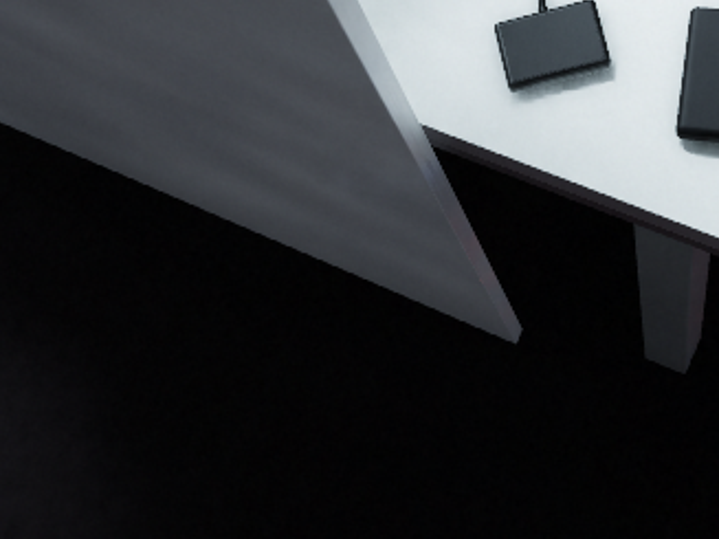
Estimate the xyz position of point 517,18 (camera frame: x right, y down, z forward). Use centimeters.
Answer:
(11.2, -17.7, 97.3)

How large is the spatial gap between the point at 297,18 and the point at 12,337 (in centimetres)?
114.4

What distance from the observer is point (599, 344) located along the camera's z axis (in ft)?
5.490

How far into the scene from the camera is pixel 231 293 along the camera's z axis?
1.785 metres

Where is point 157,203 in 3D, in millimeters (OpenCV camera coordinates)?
(-269, -88, 1837)

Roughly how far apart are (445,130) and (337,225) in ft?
1.575

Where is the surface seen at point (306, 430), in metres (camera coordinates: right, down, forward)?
(-0.065, 0.197, 1.723)

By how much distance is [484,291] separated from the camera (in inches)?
56.12

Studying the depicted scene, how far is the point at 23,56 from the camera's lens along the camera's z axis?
1.330 meters

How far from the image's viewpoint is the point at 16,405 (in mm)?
1810

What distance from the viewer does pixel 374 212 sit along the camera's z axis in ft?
4.196

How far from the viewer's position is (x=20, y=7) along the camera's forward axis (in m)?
1.118

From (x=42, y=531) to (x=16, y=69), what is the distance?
0.636 m

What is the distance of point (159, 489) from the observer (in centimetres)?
174.4

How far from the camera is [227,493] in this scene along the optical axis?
1725 mm
